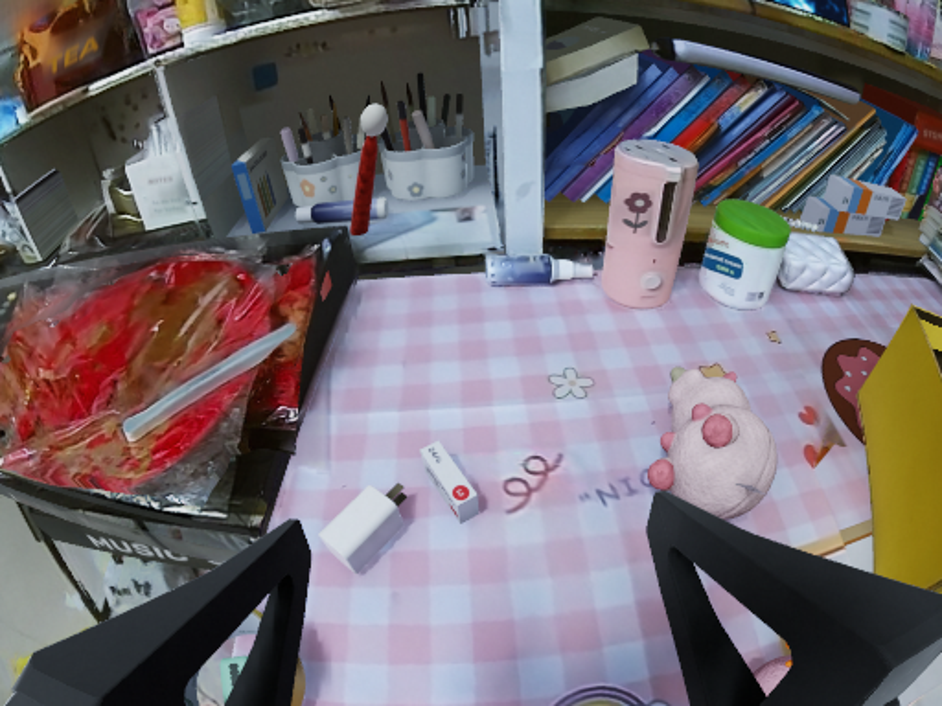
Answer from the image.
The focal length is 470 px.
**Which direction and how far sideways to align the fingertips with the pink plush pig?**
14.6 centimeters right.

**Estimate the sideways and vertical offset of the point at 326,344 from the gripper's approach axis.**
13.4 centimeters left, 7.6 centimeters down.

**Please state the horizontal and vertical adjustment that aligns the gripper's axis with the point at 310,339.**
13.7 centimeters left, 5.7 centimeters down.

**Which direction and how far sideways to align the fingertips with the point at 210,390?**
20.2 centimeters left.

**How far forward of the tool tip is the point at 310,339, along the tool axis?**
29.1 centimeters.

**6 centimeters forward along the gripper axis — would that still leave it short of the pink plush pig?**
Yep.

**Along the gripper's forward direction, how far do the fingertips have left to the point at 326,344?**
32.6 centimeters.

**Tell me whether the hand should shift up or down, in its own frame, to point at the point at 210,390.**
Down.

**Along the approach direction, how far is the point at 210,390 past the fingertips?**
21.3 centimeters.

